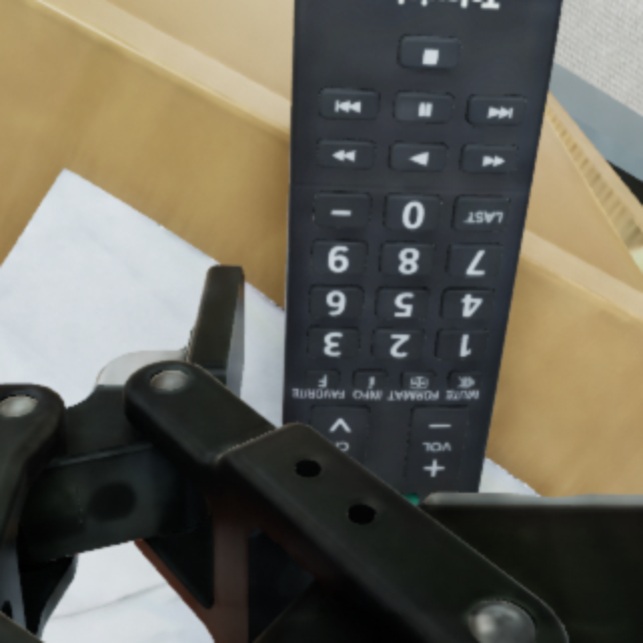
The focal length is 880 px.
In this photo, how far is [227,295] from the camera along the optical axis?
0.146 m

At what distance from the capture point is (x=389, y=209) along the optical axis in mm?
172

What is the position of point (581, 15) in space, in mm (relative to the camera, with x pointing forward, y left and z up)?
(922, -283, 333)

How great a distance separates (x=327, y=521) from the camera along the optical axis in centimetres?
8.9

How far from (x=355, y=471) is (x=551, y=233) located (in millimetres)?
160

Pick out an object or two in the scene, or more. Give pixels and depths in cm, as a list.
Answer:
- black remote control (451, 119): 16.4 cm

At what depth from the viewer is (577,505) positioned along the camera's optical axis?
104mm

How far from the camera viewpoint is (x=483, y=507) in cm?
10.3

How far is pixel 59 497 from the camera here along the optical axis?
114 mm

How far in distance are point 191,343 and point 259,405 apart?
97mm

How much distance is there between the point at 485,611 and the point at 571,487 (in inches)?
7.16

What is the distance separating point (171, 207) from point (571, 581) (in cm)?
13.3

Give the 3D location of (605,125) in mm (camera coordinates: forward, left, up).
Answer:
(539, -179, 124)

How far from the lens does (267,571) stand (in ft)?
0.340

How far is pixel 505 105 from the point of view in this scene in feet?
0.530
